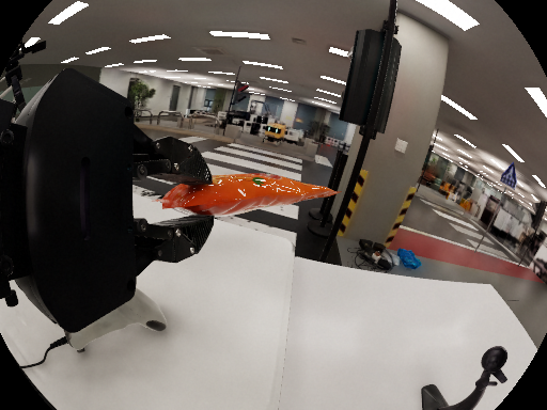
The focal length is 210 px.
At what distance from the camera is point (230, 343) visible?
0.270 meters

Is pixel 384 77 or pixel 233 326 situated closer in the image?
pixel 233 326

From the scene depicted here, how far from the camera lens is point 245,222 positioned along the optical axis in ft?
6.929

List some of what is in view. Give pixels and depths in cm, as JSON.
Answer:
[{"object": "orange snack bag", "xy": [225, 191], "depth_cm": 18.2}]

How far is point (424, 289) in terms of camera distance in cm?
53.2

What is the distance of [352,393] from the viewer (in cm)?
23.8

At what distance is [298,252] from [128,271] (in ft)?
6.051

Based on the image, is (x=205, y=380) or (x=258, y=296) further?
(x=258, y=296)

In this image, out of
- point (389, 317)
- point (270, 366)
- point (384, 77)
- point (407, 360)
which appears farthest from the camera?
point (384, 77)

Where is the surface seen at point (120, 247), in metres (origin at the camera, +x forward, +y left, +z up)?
(0.062, 0.058, -0.016)

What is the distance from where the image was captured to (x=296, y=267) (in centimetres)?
54.9

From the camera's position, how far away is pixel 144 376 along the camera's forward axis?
174mm

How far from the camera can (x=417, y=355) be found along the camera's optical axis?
307 millimetres

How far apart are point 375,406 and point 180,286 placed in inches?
16.90

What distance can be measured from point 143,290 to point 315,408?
0.360 meters

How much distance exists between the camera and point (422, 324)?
1.298 feet

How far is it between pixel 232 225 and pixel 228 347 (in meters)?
0.367

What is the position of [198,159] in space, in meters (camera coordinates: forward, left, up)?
(0.160, 0.062, 0.037)
